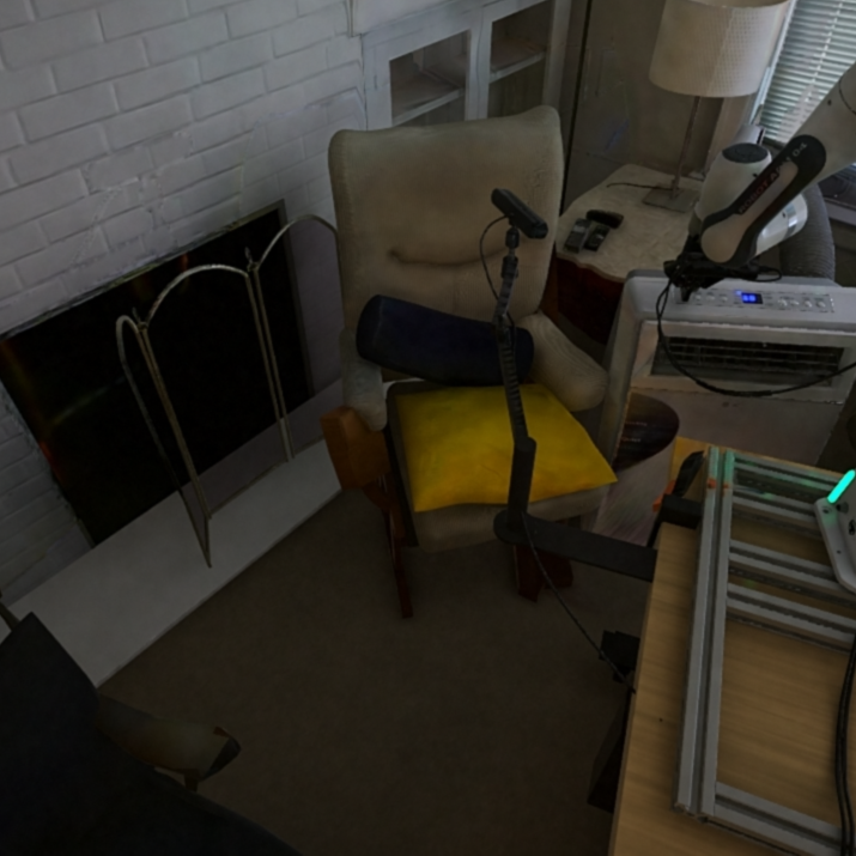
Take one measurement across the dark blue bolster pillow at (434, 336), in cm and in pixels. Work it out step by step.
Real size ~ 17.5 cm
Edge pixels: (424, 380), (441, 311)
Apparent size = sqrt((441 - 424)**2 + (380 - 311)**2) = 71 px
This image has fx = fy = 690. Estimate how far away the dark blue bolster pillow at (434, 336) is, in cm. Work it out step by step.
Distance from the camera = focal length * real size / apparent size = 690 * 17.5 / 71 = 170.1 cm
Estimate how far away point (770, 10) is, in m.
1.765
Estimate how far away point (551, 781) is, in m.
1.561
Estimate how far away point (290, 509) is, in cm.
213.4
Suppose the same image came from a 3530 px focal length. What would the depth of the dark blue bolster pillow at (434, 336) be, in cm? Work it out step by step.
Distance from the camera = focal length * real size / apparent size = 3530 * 17.5 / 71 = 870.1 cm
